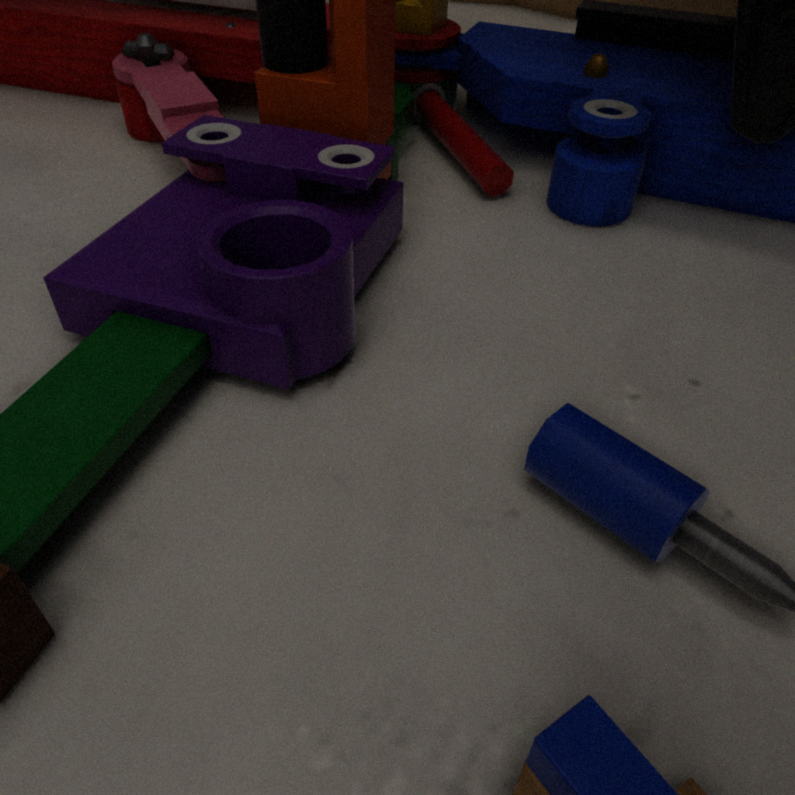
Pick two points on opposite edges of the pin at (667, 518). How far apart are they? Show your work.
Physical span ≈ 1.6 cm
Opposite edges: (645, 555), (692, 479)
Apparent span = √((692 - 645)² + (555 - 479)²) = 89 px
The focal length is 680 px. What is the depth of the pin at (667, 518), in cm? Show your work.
Distance from the camera = focal length × physical span / apparent span = 680 × 1.6 / 89 = 12.2 cm
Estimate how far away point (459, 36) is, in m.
0.266
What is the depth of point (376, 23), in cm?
19.0
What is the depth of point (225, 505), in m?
0.136
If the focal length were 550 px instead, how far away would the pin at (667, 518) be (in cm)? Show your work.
Distance from the camera = focal length × physical span / apparent span = 550 × 1.6 / 89 = 9.9 cm
